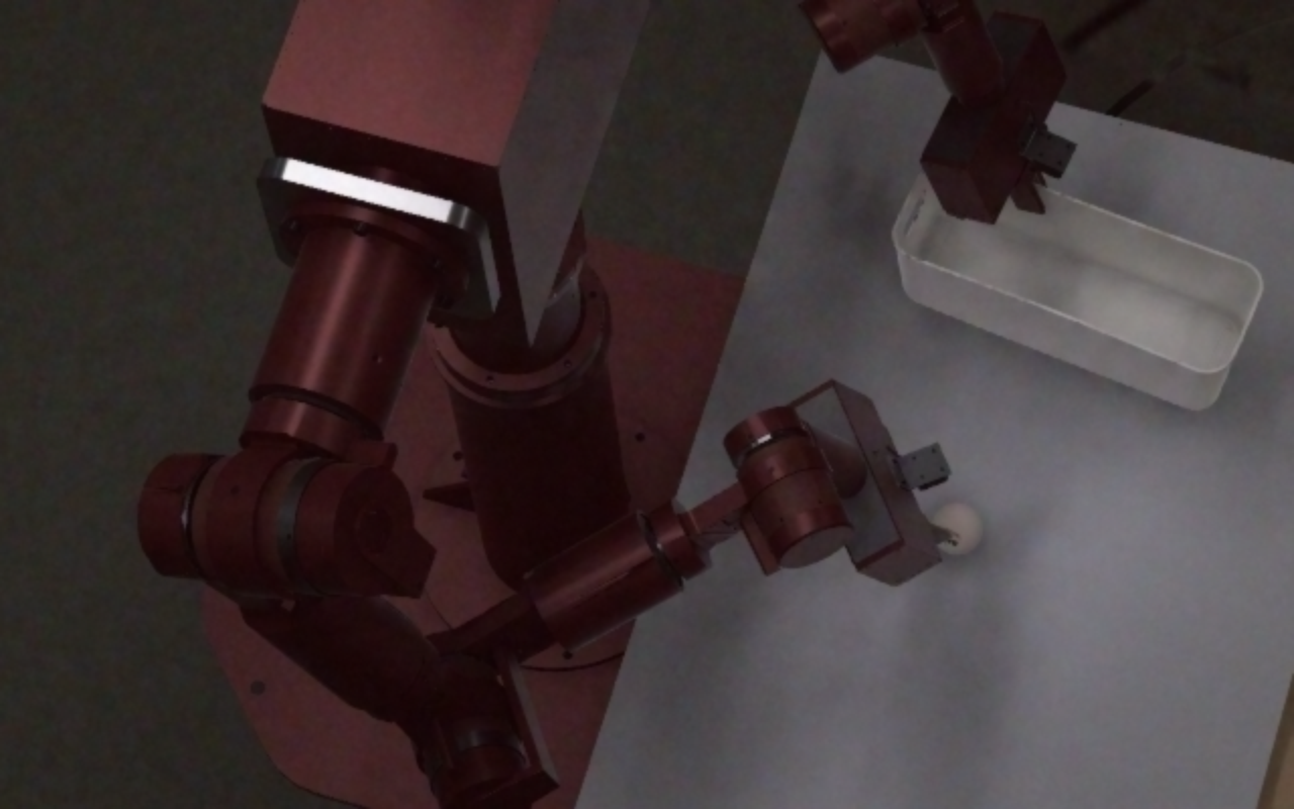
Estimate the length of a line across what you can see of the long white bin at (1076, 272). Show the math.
Physical size ≈ 12.2 cm
Edges: (1042, 351), (1098, 208)
Apparent size = √((1098 − 1042)² + (351 − 208)²) = 154 px
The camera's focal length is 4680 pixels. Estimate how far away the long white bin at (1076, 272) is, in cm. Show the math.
Depth = focal length × physical size / apparent size = 4680 × 12.2 / 154 = 370.8 cm
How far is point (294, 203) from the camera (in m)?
3.062
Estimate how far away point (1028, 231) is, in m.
3.674
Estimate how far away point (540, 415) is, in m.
3.650
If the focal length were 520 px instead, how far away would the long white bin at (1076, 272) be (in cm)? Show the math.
Depth = focal length × physical size / apparent size = 520 × 12.2 / 154 = 41.2 cm
